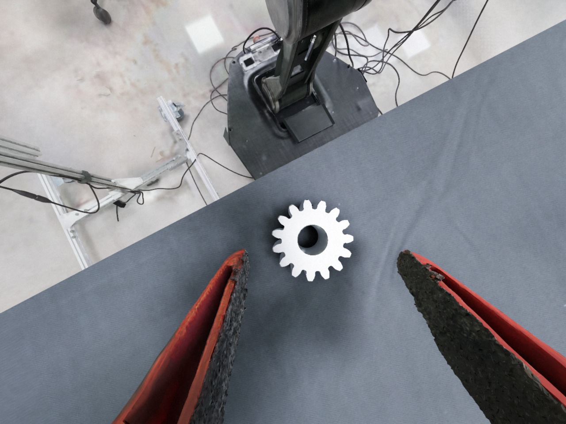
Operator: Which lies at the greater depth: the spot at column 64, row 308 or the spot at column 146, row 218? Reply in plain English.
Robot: My answer is the spot at column 146, row 218.
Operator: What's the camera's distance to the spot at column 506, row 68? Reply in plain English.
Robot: The camera is 12.4 cm from the spot at column 506, row 68.
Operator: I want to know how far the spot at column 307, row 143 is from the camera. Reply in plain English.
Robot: 71.4 cm from the camera.
